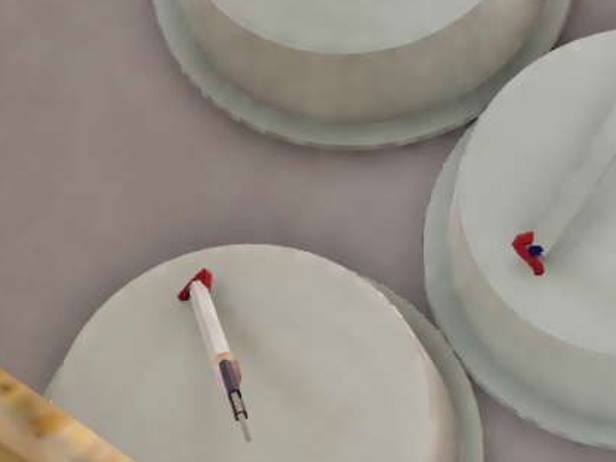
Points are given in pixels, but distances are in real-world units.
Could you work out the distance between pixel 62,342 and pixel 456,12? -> Around 3.3 in.
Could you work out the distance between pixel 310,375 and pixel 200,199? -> Around 2.0 in.
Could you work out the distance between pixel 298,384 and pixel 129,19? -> Around 3.5 in.
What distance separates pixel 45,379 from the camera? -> Around 21.0 in.
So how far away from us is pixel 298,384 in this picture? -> Around 19.9 in.
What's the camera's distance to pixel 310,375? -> Around 19.9 in.
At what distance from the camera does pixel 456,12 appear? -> Around 21.0 in.
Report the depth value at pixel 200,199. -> Around 21.5 in.
